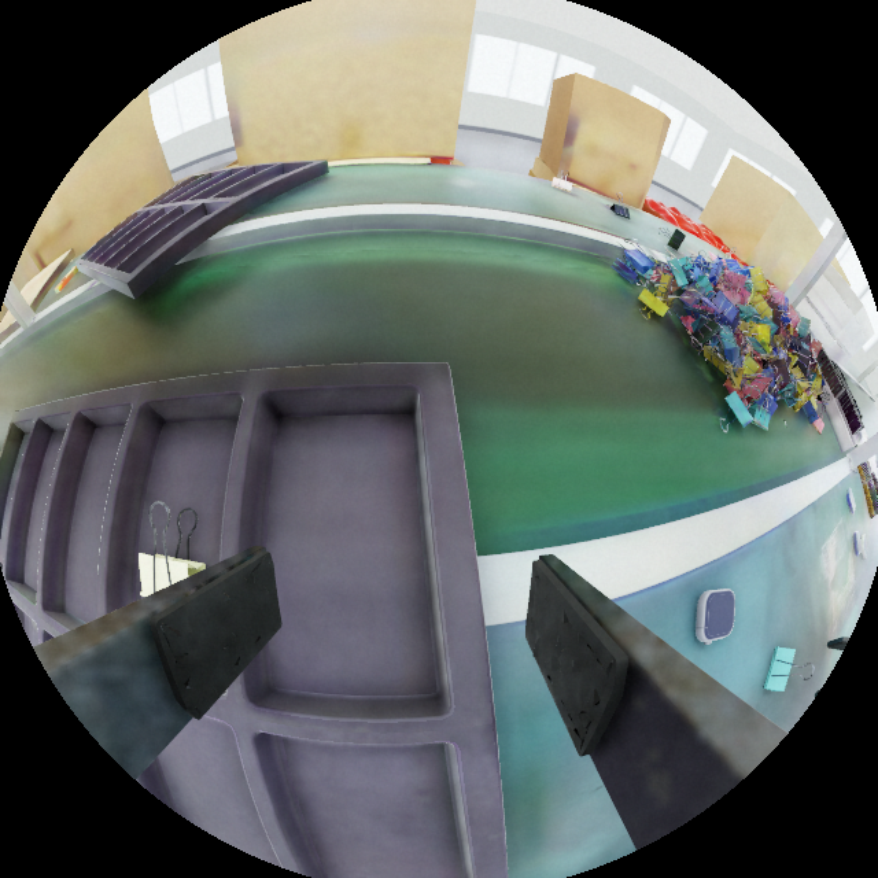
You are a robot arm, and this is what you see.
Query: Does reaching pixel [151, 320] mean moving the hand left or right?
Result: Left.
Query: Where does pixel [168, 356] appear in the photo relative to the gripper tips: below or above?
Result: Above.
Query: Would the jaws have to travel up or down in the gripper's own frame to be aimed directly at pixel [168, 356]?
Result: Up.
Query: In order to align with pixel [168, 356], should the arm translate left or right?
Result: Left.
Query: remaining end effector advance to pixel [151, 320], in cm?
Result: 18.1 centimeters.
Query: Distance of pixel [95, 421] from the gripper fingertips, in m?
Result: 0.311 meters.
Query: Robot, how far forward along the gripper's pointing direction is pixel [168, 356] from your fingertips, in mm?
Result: 159 millimeters.
